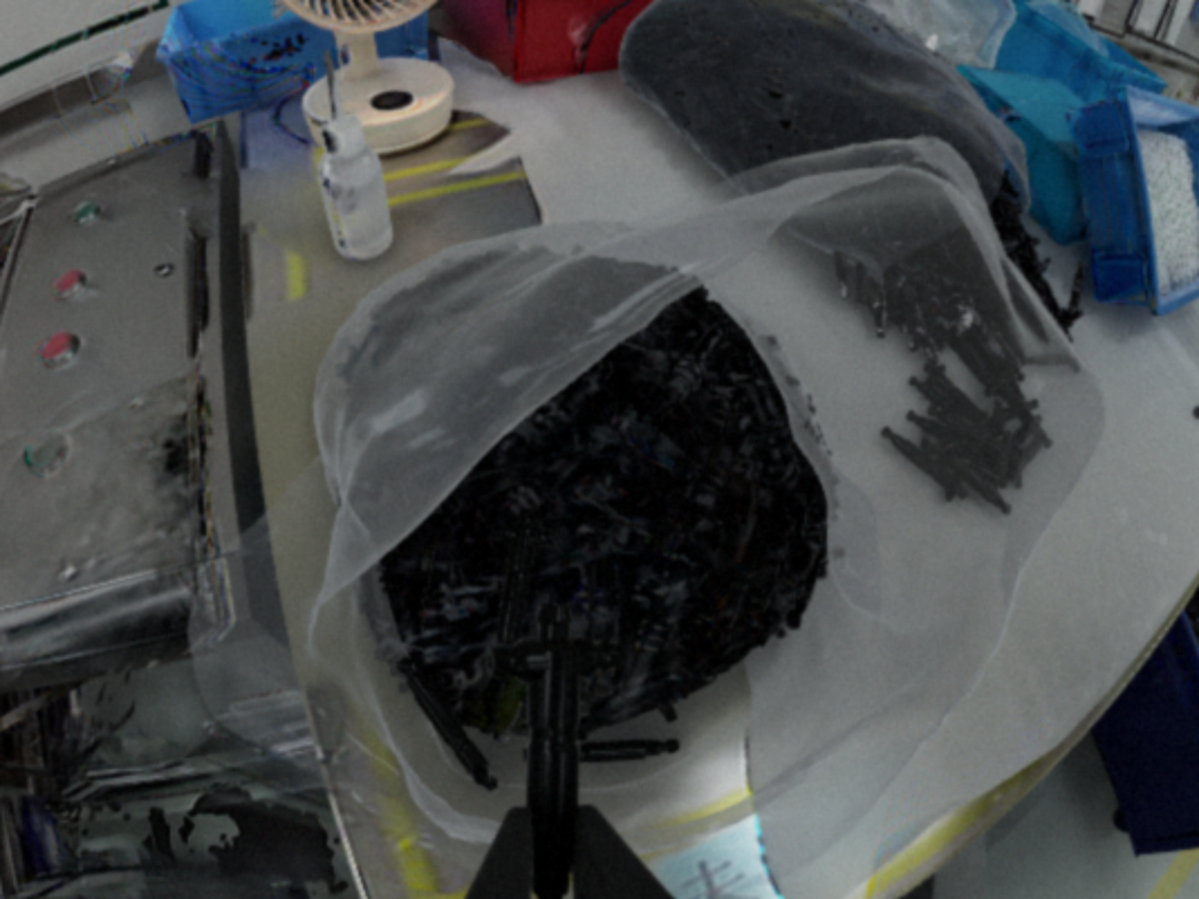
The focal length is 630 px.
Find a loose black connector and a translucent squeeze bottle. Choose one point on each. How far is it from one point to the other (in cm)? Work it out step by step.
Loose black connector: pixel (552, 727), depth ~ 8.5 cm
Translucent squeeze bottle: pixel (366, 191), depth ~ 32.0 cm
Gap across the image ~ 17.8 cm
Depth gap = 32.0 - 8.5 = 23.5 cm
Straight-line distance = sqrt(gap across the image**2 + depth gap**2) = sqrt(17.8**2 + 23.5**2) = 29.5 cm
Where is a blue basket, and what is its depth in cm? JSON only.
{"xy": [1108, 236], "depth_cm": 32.0}
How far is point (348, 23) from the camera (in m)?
0.330
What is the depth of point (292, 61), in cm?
46.1
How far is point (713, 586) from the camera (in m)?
0.206
